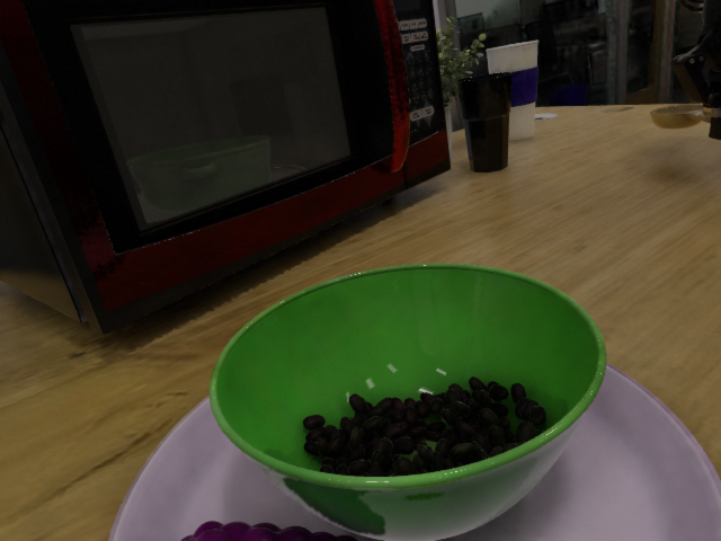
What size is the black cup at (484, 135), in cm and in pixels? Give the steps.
Physical span ≈ 14.6 cm
Edge pixels: (484, 74), (484, 172)
Span in pixels = 172 - 74 = 98 px
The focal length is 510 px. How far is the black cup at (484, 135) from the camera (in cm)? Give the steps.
Distance from the camera = focal length × physical span / span in pixels = 510 × 14.6 / 98 = 76.0 cm
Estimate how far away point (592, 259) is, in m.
0.43
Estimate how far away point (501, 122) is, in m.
0.72
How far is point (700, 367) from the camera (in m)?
0.28
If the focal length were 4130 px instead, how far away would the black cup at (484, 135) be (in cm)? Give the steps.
Distance from the camera = focal length × physical span / span in pixels = 4130 × 14.6 / 98 = 615.3 cm
